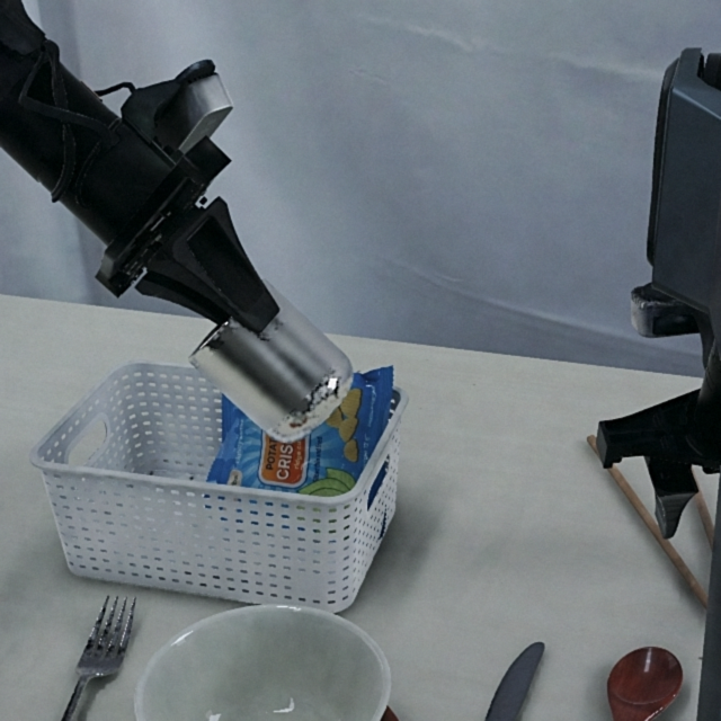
distance from camera to the brown wooden chopstick seen at (614, 470)? Round it.
=> 91 cm
what depth is the silver metal cup seen at (300, 379) at
Round it.
=> 72 cm
Based on this photo, what's the distance between the point at (441, 365) and the silver metal knife seen at (509, 709)? Round it.
=> 42 cm
Please determine how far apart the brown wooden spoon seen at (637, 694) and the point at (500, 557) are. Round it.
=> 15 cm
Could you tell me how far apart the white basket seen at (249, 567) and the silver metal cup seen at (300, 379) really are? Round it.
=> 14 cm
How far off is the white basket seen at (249, 567) from whoever took this picture? Round it.
=> 78 cm
Depth of the silver metal fork seen at (107, 665) from the viewer? Round it.
=> 75 cm
Estimate the distance from the camera to the brown wooden spoon seen at (637, 694). Round it.
=> 70 cm
